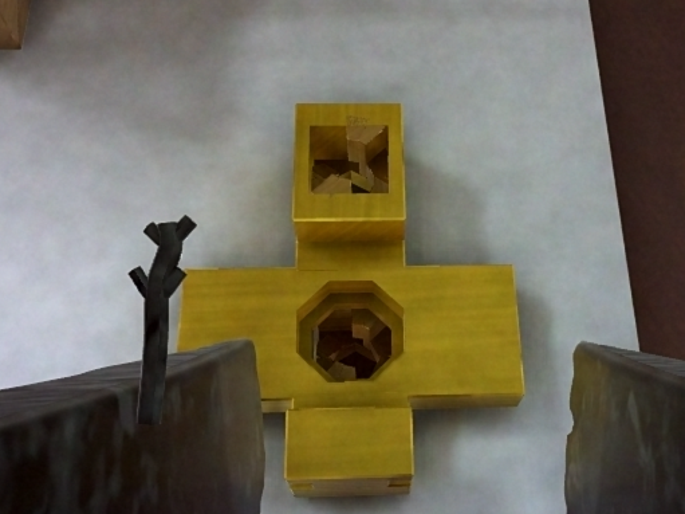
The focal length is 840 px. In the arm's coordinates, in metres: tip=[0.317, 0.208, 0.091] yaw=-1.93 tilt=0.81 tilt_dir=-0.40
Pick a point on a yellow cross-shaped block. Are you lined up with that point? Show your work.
Yellow cross-shaped block: at (479, 329)
Where the gripper would land if lowered vertically: (408, 462)
Gap right in the image ≈ 0.011 m
Gap up in the image ≈ 0.020 m
Image right, in the arm's axes = (cos(yaw), sin(yaw)) = (cos(-1.93), sin(-1.93)) = (-0.352, -0.936)
Image up, in the arm's axes = (-sin(yaw), cos(yaw)) = (0.936, -0.352)
Move = gap right × image right + gap up × image up = 0.011 × (-0.352, -0.936) + 0.020 × (0.936, -0.352) = (0.015, -0.017) m
Target = tip + move = (0.317, 0.208) + (0.015, -0.017) = (0.332, 0.191) m
Length of the move = √(0.015² + (-0.017)²) = 0.023 m
Lined up (within 0.02 m)? 0.023 ≥ 0.02, so no
